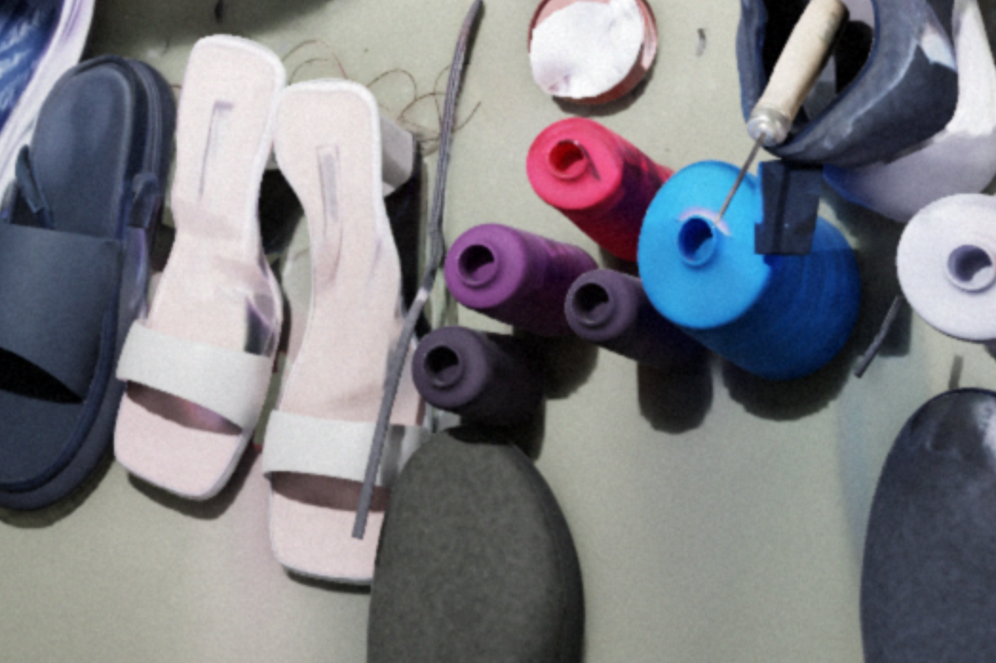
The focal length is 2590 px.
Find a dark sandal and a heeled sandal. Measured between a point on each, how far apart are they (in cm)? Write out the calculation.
Dark sandal: at (29, 297), depth: about 130.3 cm
Heeled sandal: at (225, 274), depth: about 130.3 cm
Offset in the image plane: about 9.9 cm
Depth offset = 130.3 - 130.3 = 0.0 cm
Total distance = sqrt(offset in the image plane^2 + depth offset^2) = sqrt(9.9^2 + 0.0^2) = 9.9 cm
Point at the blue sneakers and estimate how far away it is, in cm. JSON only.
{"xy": [29, 8], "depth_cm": 138.4}
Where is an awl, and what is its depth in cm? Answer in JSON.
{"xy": [784, 86], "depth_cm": 108.7}
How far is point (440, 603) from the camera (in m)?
1.171
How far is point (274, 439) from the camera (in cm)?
124.9
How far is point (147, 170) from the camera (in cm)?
135.1
